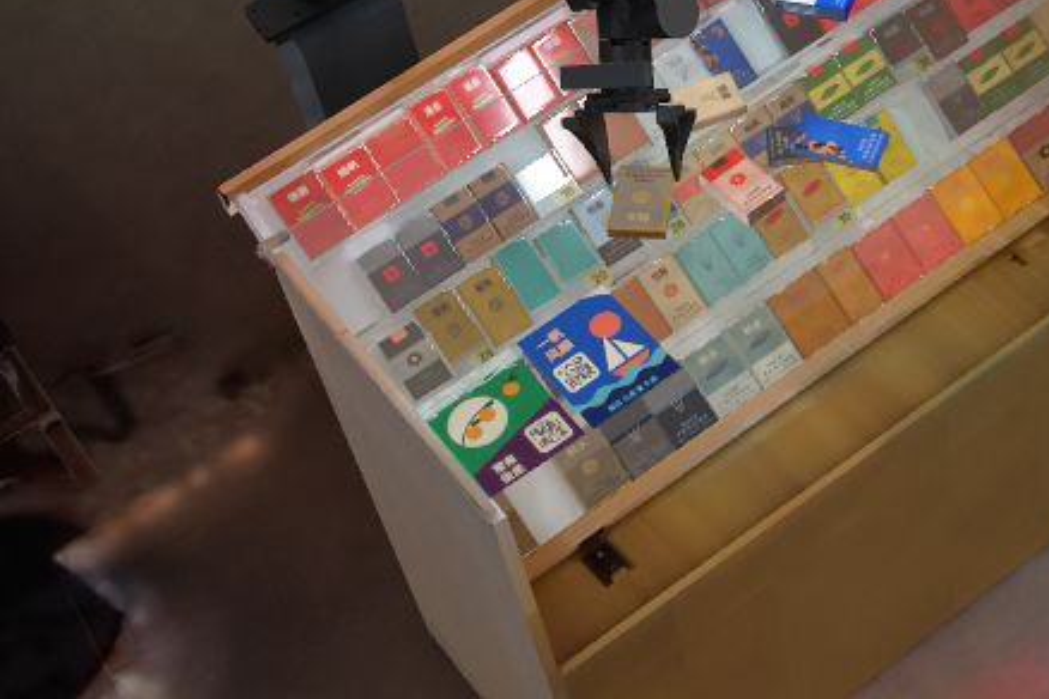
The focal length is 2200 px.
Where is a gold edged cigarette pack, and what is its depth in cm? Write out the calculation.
Position in the image: (647, 209)
Opposite edges: (613, 198), (670, 206)
Apparent size = √((670 − 613)² + (206 − 198)²) = 58 px
Physical size ≈ 6.6 cm
Depth = focal length × physical size ÷ apparent size = 2200 × 6.6 ÷ 58 = 250.3 cm
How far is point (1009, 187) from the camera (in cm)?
282.3
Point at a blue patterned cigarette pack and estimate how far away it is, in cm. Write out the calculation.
Position in the image: (829, 137)
Opposite edges: (795, 133), (883, 152)
Apparent size = √((883 − 795)² + (152 − 133)²) = 90 px
Physical size ≈ 10.2 cm
Depth = focal length × physical size ÷ apparent size = 2200 × 10.2 ÷ 90 = 249.3 cm
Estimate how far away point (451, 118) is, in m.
2.668
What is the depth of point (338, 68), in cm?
273.4
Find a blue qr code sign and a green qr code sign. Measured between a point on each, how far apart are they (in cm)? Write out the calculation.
Blue qr code sign: pixel (580, 362), depth ≈ 234.5 cm
Green qr code sign: pixel (496, 451), depth ≈ 229.3 cm
Offset across the image ≈ 12.6 cm
Depth offset = 234.5 − 229.3 = 5.2 cm
Distance = √(offset across the image² + depth offset²) = √(12.6² + 5.2²) = 13.6 cm
